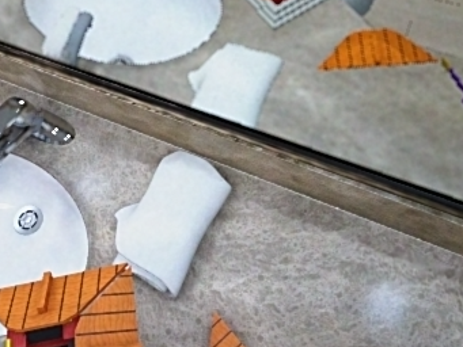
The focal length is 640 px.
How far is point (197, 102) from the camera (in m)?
0.960
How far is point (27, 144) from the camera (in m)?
1.222
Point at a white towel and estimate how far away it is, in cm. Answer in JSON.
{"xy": [156, 232], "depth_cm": 105.1}
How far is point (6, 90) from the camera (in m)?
1.293
